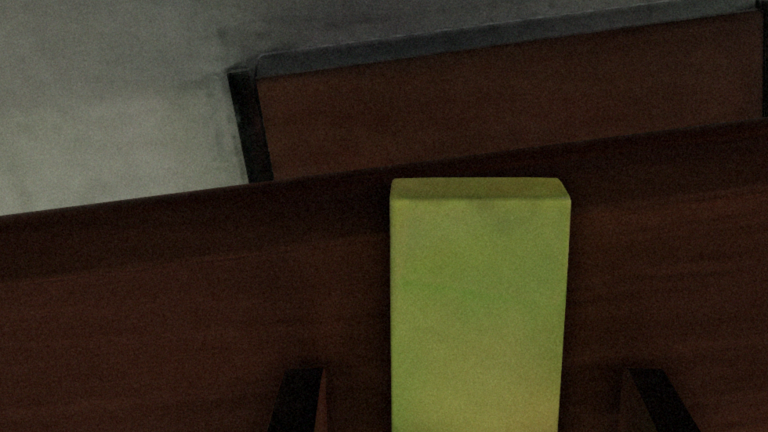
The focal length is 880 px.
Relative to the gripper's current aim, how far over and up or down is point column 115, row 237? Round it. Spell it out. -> Seven centimetres to the left / three centimetres up.
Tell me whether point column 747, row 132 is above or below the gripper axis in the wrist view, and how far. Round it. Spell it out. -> Five centimetres up.
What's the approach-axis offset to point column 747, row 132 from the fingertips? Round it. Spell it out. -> One centimetre.
